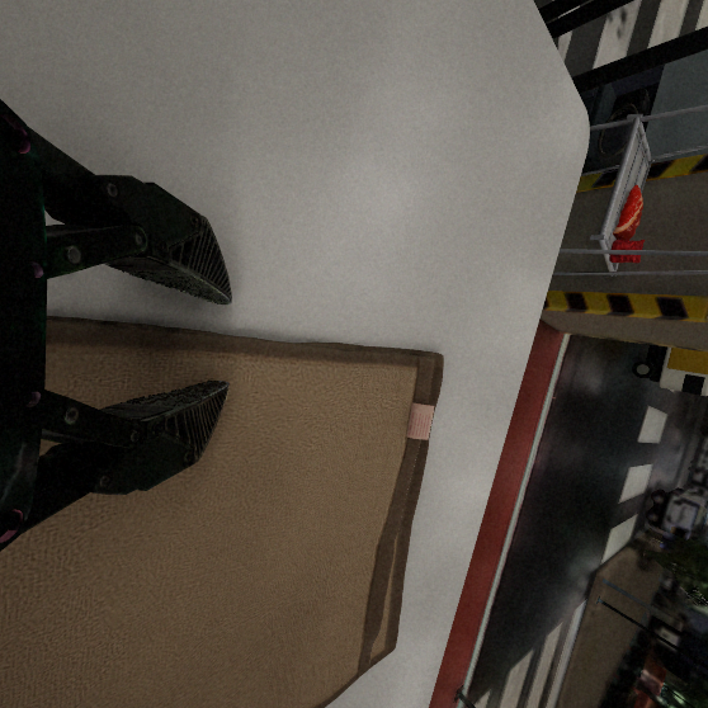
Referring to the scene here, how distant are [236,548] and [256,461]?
6.0cm

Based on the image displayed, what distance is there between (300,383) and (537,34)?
40.1 centimetres

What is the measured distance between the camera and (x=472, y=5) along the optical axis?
0.283 m

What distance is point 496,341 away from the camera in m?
0.401

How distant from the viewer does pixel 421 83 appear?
26.5 centimetres

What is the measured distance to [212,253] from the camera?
161mm

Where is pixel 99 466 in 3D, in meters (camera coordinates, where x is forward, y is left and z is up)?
(0.102, 0.074, -0.033)

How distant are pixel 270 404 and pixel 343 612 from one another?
8.47 inches

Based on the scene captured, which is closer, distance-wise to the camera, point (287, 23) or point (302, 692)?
point (287, 23)

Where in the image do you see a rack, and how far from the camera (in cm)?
(638,147), 148.3 cm

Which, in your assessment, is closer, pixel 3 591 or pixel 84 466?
pixel 84 466

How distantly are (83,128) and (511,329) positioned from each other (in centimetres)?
40.7

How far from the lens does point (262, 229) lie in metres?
0.210

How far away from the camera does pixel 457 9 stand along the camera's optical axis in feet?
0.899

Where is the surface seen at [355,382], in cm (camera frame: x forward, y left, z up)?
(26.5, -0.1, -2.2)

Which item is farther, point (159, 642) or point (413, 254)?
point (413, 254)

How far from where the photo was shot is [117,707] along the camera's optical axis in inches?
7.75

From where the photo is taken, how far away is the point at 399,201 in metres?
0.272
